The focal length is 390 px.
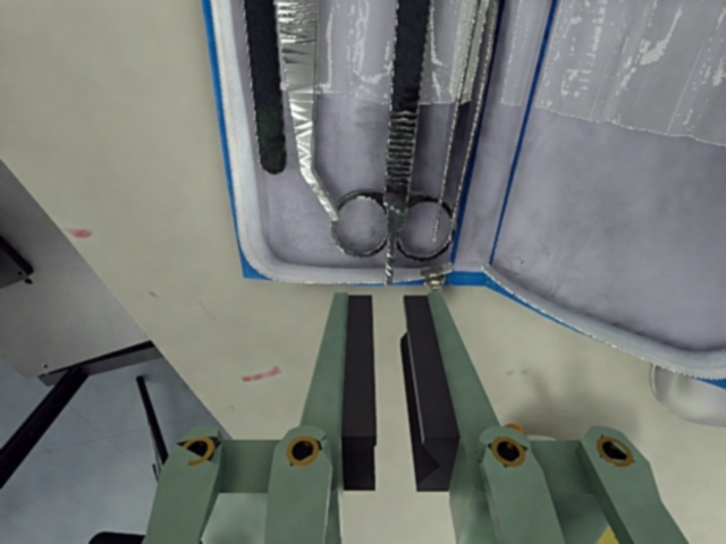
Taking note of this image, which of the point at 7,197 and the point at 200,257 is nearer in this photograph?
the point at 200,257

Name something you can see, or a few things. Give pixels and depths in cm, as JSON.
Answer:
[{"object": "straight tweezers", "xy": [479, 79], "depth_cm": 11.3}, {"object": "curved tweezers", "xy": [303, 26], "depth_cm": 10.6}, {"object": "chair", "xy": [159, 450], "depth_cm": 106.9}, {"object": "scissors", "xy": [362, 253], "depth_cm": 14.8}]

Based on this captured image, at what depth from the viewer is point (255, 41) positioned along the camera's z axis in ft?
0.36

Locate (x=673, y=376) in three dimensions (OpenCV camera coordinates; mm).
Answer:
(125, 42, 158)

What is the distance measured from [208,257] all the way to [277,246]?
0.096 feet

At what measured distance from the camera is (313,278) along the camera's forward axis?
6.00 inches

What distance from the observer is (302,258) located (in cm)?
15.5

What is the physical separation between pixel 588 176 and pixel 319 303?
109 mm

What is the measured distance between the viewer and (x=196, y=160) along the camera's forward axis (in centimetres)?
13.5

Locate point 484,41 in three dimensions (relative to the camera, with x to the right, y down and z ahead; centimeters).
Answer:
(3.4, -6.4, 10.9)

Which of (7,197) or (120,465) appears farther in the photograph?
(120,465)

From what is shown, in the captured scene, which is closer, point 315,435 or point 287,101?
point 315,435

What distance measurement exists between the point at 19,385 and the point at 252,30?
5.472 feet

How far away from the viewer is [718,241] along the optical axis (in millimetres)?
100

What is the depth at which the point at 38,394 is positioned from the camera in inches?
51.56

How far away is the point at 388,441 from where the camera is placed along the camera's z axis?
0.22 m

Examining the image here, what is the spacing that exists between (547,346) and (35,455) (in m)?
1.99

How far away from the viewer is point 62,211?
0.478 ft
